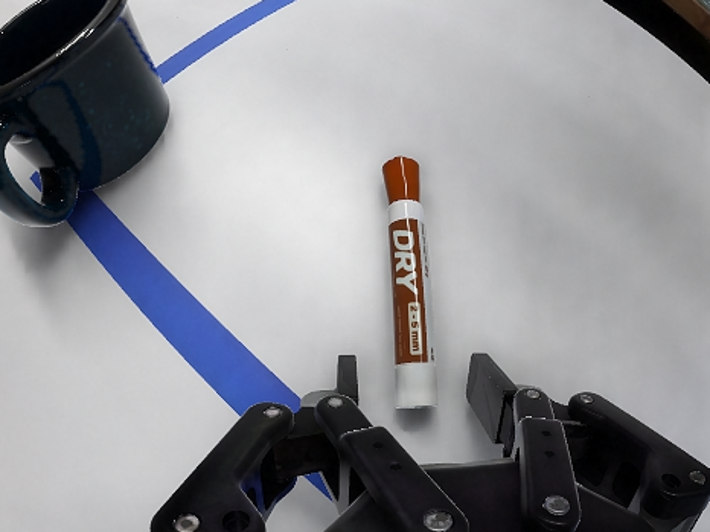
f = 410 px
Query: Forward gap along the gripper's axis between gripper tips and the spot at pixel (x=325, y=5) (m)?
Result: around 0.157 m
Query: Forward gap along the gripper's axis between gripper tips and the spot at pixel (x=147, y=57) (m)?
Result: around 0.054 m
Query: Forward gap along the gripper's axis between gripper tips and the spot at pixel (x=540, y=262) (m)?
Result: around 0.035 m
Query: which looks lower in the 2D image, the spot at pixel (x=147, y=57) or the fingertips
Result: the fingertips
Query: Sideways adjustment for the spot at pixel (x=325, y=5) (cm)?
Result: left 4.0 cm
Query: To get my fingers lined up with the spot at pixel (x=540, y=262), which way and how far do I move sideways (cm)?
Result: right 7.3 cm
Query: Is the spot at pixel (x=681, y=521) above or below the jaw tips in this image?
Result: below
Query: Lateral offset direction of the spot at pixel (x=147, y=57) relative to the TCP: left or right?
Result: left
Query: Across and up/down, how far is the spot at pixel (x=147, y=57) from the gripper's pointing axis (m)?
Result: left 0.136 m, then up 0.157 m
